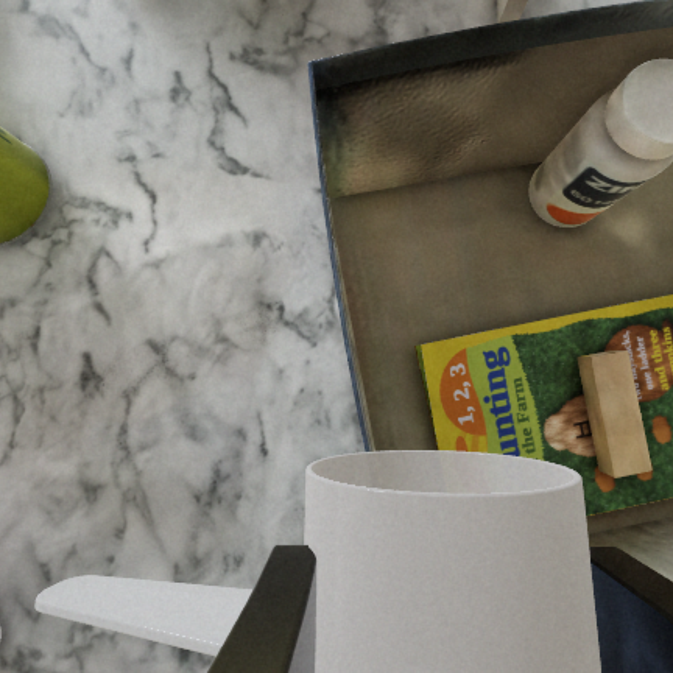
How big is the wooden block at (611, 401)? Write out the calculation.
Physical size ≈ 7.7 cm
Endpoints: (601, 352), (626, 474)
Size in the image = √((626 - 601)² + (474 - 352)²) = 125 px
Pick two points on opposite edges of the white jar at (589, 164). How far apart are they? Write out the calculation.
Physical size ≈ 5.1 cm
Endpoints: (562, 138), (623, 197)
Size in the image = √((623 - 562)² + (197 - 138)²) = 85 px
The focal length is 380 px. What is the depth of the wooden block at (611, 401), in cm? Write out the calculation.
Depth = focal length × physical size / size in the image = 380 × 7.7 / 125 = 23.4 cm
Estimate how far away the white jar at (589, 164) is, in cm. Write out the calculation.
Depth = focal length × physical size / size in the image = 380 × 5.1 / 85 = 22.8 cm
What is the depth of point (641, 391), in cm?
25.3
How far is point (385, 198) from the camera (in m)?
0.277
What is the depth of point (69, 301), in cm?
26.8
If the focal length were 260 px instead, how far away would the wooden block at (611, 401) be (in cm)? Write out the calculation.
Depth = focal length × physical size / size in the image = 260 × 7.7 / 125 = 16.0 cm
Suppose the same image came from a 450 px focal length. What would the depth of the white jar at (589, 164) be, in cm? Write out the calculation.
Depth = focal length × physical size / size in the image = 450 × 5.1 / 85 = 27.0 cm
